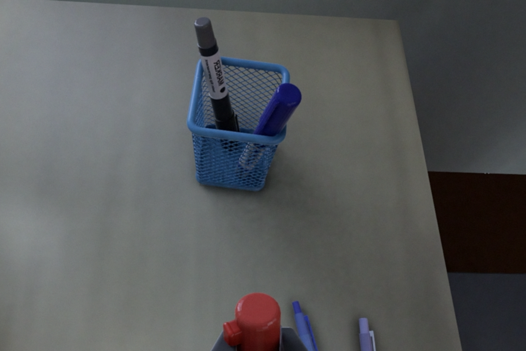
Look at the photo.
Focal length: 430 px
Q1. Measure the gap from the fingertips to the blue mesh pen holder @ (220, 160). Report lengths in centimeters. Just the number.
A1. 34

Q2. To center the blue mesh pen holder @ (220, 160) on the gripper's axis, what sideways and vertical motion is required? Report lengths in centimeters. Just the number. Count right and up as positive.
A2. (-3, -8)

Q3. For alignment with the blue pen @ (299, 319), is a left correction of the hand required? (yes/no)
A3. No.

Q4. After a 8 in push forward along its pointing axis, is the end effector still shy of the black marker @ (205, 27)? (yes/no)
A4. Yes.

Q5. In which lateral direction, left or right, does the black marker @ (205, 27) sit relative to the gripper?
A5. left

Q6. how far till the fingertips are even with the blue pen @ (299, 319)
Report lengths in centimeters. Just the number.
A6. 20

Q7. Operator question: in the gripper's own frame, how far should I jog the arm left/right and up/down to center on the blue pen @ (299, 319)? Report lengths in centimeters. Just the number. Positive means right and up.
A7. (4, -18)

